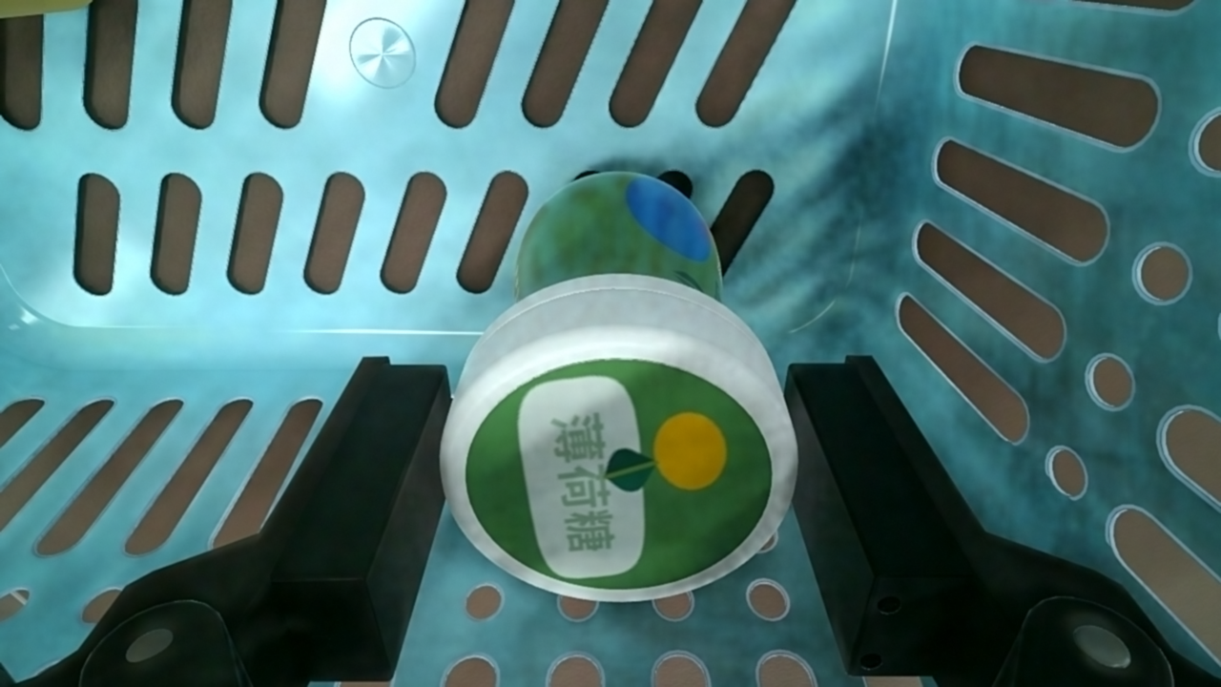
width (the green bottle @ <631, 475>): 5.1 cm
